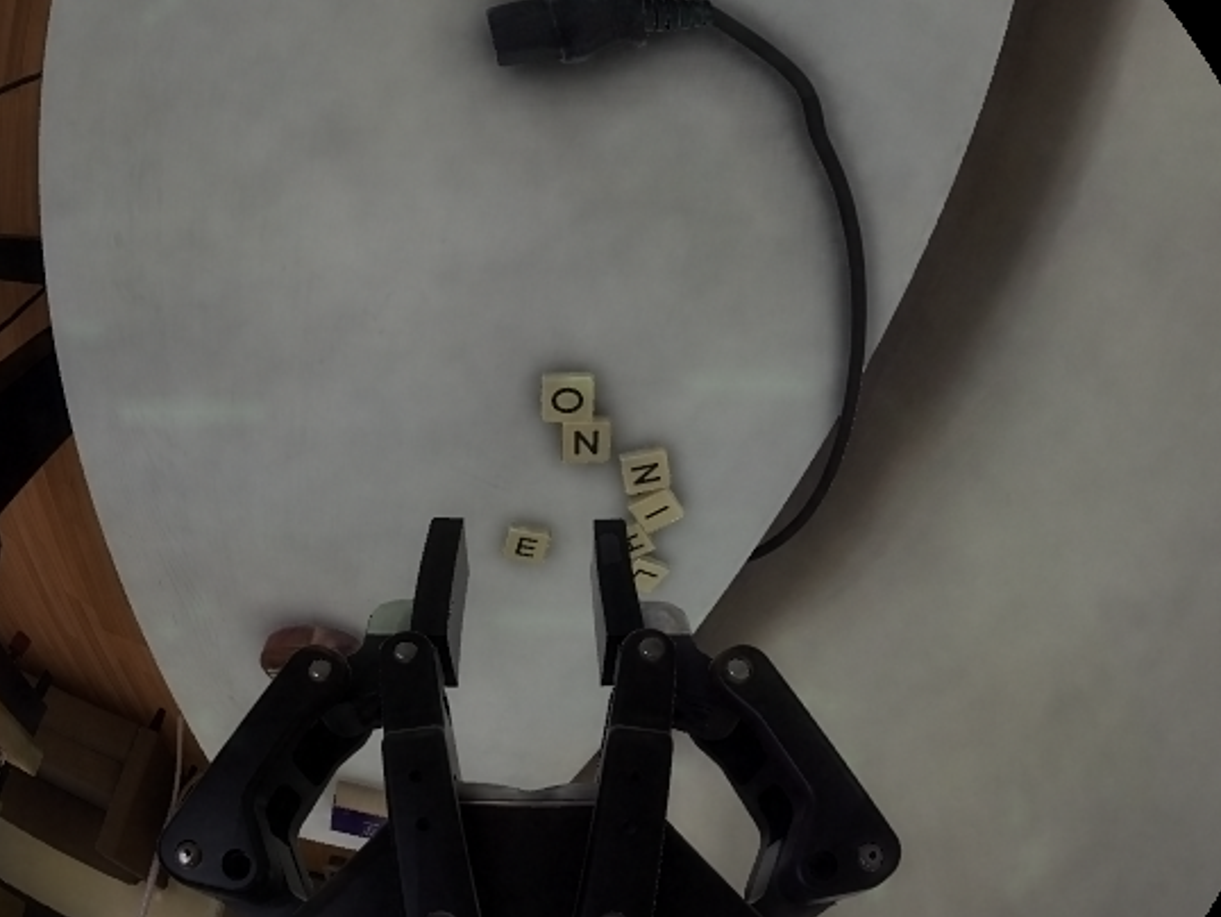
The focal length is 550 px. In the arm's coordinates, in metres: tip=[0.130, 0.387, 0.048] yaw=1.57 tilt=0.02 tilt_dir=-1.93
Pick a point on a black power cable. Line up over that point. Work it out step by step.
Black power cable: pixel (563, 35)
Spot straight below the gripper: (532, 410)
Gap right in the picture ≈ 0.010 m
Gap up in the picture ≈ 0.132 m
Picture right, in the arm's axes = (cos(yaw), sin(yaw)) = (cos(1.57), sin(1.57)) = (0.001, 1.000)
Picture up, in the arm's axes = (-sin(yaw), cos(yaw)) = (-1.000, 0.001)
Move = gap right × picture right + gap up × picture up = 0.010 × (0.001, 1.000) + 0.132 × (-1.000, 0.001) = (-0.132, 0.010) m
New position = tip + move = (0.130, 0.387) + (-0.132, 0.010) = (-0.002, 0.397) m
Length of the move = √((-0.132)² + 0.010²) = 0.132 m
Lined up to begin with (within 0.02 m)? 0.132 ≥ 0.02, so no
